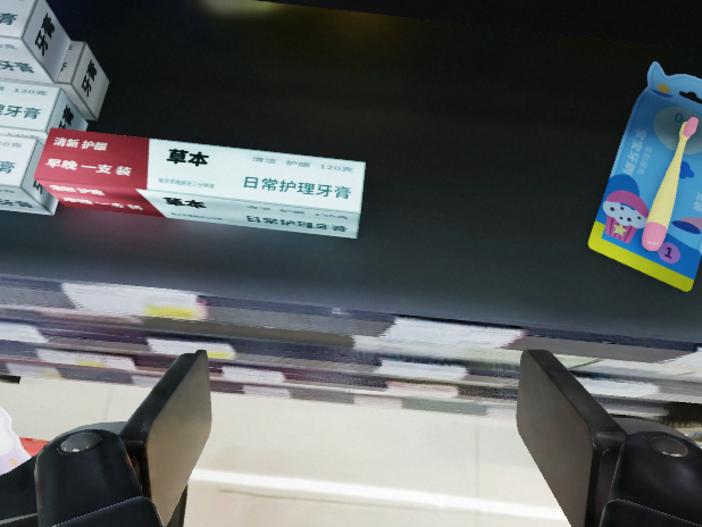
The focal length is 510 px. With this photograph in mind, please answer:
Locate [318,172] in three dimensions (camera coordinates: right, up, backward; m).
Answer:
(-0.023, 0.064, -0.357)

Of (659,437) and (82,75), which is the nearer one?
(659,437)

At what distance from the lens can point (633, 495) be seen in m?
0.065

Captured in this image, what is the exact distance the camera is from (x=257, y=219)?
37.5 cm

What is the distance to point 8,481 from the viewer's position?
3.01 inches

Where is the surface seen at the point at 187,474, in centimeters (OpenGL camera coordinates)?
(-3.4, -4.3, -10.5)

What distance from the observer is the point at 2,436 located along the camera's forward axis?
1.263 ft

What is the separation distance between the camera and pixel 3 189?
34.8 centimetres

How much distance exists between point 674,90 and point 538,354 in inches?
17.64

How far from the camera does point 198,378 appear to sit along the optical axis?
4.40 inches

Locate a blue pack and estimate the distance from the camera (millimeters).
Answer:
[673,136], 432 millimeters

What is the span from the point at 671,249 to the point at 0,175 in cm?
49.4

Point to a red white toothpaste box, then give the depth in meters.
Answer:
[117,182], 0.347 meters

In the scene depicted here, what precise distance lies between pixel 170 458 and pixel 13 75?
384 mm

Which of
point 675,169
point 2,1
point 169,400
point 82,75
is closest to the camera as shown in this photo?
point 169,400

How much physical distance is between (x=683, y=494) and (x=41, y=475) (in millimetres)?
85

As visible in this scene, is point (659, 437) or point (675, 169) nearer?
point (659, 437)

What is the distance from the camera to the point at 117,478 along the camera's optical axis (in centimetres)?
6.8

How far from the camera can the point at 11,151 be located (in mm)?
351
